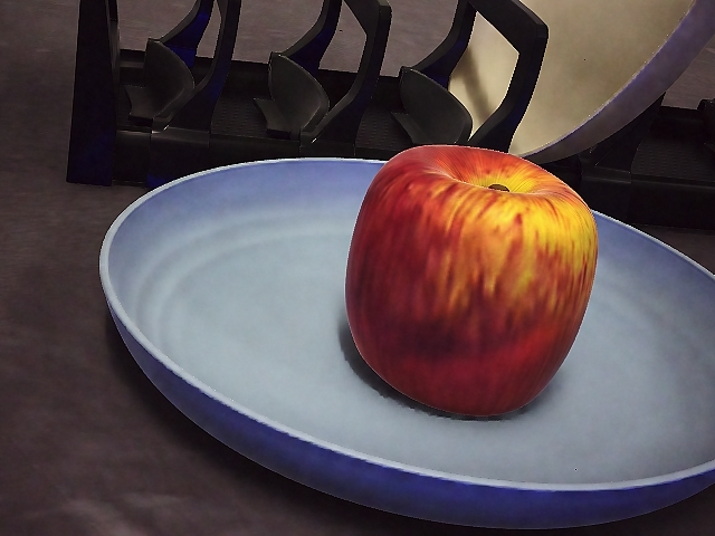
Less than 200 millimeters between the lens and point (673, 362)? No
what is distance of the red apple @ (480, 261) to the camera 308 millimeters
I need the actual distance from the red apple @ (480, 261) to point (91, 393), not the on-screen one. 109 millimeters
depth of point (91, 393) 325 millimeters
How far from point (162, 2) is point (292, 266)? 347 millimeters
